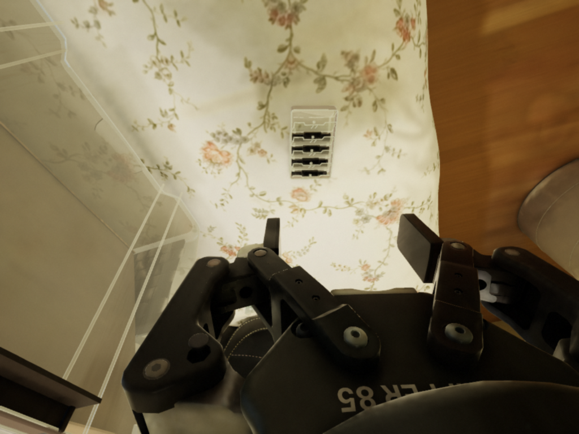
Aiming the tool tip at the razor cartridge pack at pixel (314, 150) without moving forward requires 0 millimeters to the left and 19 millimeters up.
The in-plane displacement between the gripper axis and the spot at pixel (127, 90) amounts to 180 millimeters to the left and 77 millimeters up.
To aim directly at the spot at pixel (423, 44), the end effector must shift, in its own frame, up.
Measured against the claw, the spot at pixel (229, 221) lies left.
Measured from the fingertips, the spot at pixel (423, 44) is 237 millimeters away.
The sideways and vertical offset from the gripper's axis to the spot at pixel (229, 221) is 103 millimeters to the left and 80 millimeters down.
